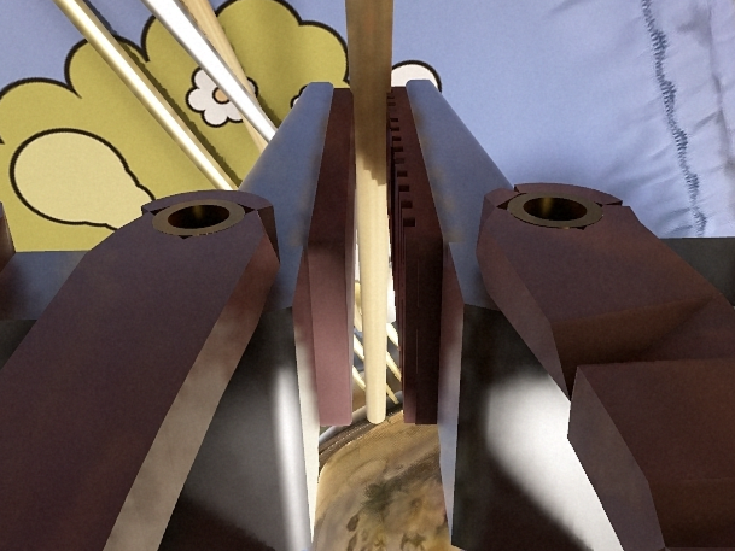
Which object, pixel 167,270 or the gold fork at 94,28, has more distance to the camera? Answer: The gold fork at 94,28
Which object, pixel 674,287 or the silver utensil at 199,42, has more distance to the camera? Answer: The silver utensil at 199,42
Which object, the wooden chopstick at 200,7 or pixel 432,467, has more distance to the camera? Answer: Pixel 432,467
